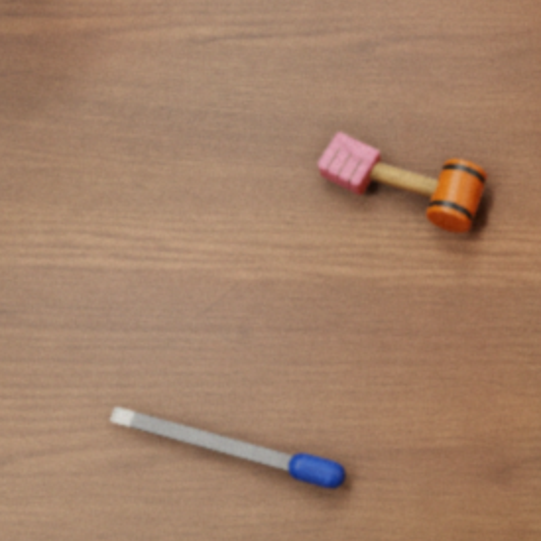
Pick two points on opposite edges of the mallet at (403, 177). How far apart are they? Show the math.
Real size ≈ 10.1 cm
Edge pixels: (324, 151), (477, 202)
Size in pixels = √((477 - 324)² + (202 - 151)²) = 161 px
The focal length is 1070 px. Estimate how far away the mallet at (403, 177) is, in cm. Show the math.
Depth = focal length × real size / size in pixels = 1070 × 10.1 / 161 = 67.1 cm
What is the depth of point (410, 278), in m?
0.662
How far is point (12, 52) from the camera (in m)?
0.704
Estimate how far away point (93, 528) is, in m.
0.598
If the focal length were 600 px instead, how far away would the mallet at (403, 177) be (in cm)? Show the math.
Depth = focal length × real size / size in pixels = 600 × 10.1 / 161 = 37.6 cm
